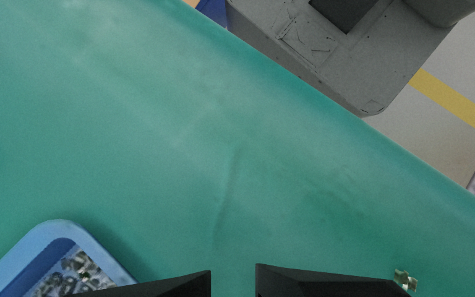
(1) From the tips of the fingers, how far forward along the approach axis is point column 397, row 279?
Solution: Approx. 35 mm
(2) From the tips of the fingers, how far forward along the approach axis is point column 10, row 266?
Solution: Approx. 19 mm
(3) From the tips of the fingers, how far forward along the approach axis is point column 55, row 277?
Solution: Approx. 33 mm
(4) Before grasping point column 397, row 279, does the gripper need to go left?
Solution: Nope
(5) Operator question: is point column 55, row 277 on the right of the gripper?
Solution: Nope
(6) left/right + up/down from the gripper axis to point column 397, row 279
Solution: Right by 94 mm, down by 16 mm
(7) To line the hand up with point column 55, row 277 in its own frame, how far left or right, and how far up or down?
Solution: Left by 101 mm, down by 14 mm
